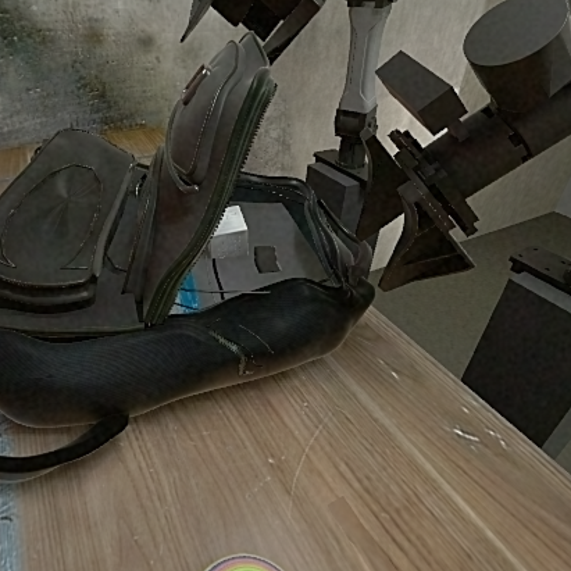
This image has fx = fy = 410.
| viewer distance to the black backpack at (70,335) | 0.337 metres |
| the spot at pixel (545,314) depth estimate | 0.670 metres |
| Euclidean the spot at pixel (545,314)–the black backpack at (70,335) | 0.639 metres |
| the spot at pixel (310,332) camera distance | 0.425 metres |
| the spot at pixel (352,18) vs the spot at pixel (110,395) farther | the spot at pixel (352,18) |
